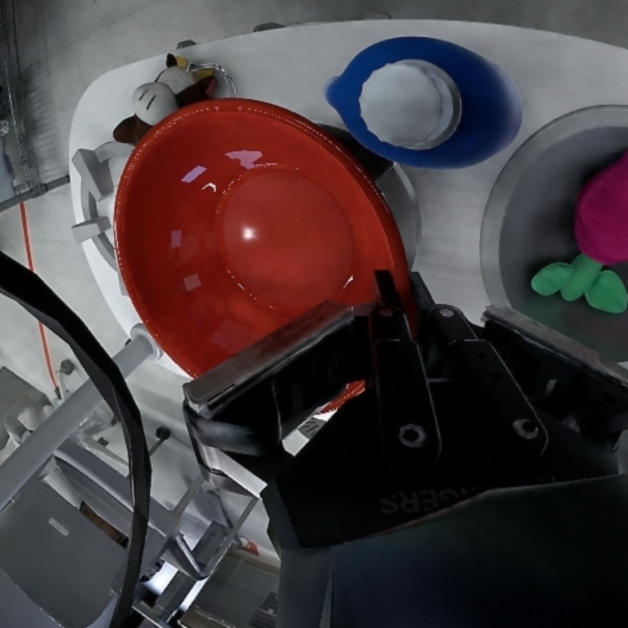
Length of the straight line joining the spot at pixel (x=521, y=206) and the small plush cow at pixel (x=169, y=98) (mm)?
Somewhere around 225 mm.

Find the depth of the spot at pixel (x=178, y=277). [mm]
It's about 229 mm away.

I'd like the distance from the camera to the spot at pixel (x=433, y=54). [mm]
That's 87 mm.

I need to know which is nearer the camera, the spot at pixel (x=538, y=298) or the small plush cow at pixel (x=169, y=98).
The small plush cow at pixel (x=169, y=98) is in front.

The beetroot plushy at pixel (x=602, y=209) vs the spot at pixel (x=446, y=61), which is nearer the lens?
The spot at pixel (x=446, y=61) is the nearer one.

